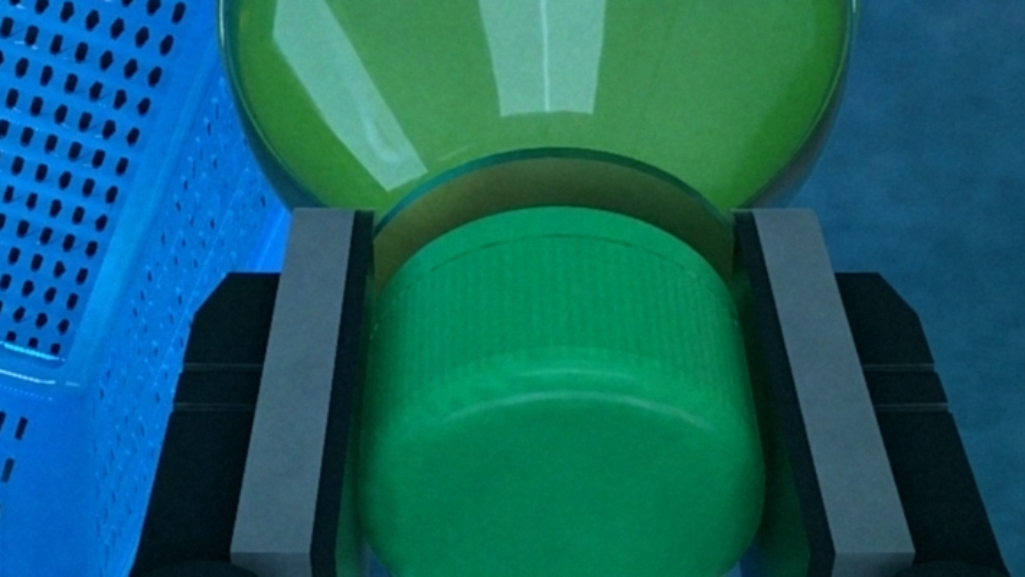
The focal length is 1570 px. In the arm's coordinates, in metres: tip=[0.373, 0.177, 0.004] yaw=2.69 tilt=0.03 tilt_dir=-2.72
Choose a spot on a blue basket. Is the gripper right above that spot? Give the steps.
Blue basket: pixel (65, 443)
Where the gripper would land: (549, 316)
Gap right in the image ≈ -0.141 m
Gap up in the image ≈ -0.300 m
Image right, in the arm's axes = (cos(yaw), sin(yaw)) = (cos(2.69), sin(2.69)) = (-0.900, 0.436)
Image up, in the arm's axes = (-sin(yaw), cos(yaw)) = (-0.436, -0.900)
Move = gap right × image right + gap up × image up = -0.141 × (-0.900, 0.436) + (-0.300) × (-0.436, -0.900) = (0.258, 0.209) m
Target = tip + move = (0.373, 0.177) + (0.258, 0.209) = (0.631, 0.386) m
Distance to move = √(0.258² + 0.209²) = 0.332 m
Lined up (within 0.02 m)? 0.332 ≥ 0.02, so no
